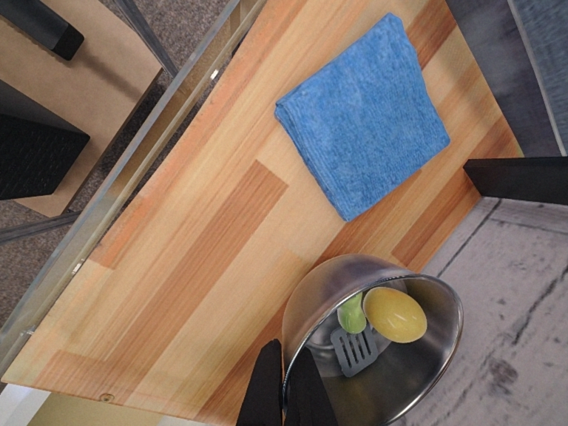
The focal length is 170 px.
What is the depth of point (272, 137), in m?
0.117
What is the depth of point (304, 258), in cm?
14.4
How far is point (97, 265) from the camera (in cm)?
11.1
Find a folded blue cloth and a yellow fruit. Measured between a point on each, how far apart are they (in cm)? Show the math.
Folded blue cloth: pixel (377, 92), depth ≈ 12.0 cm
Yellow fruit: pixel (396, 319), depth ≈ 11.0 cm
Offset in the image plane ≈ 15.3 cm
Depth offset = 12.0 − 11.0 = 1.0 cm
Distance = √(offset in the image plane² + depth offset²) = √(15.3² + 1.0²) = 15.3 cm
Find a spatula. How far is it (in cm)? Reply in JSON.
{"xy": [354, 313], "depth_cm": 10.9}
